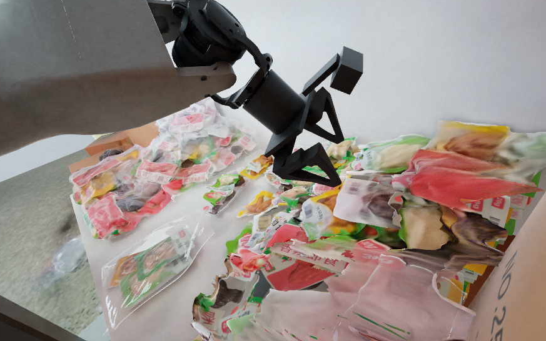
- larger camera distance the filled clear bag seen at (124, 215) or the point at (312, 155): the filled clear bag seen at (124, 215)
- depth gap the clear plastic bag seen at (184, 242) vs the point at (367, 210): 6.8 in
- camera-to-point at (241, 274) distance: 13.9 in
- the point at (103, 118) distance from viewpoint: 8.4 in
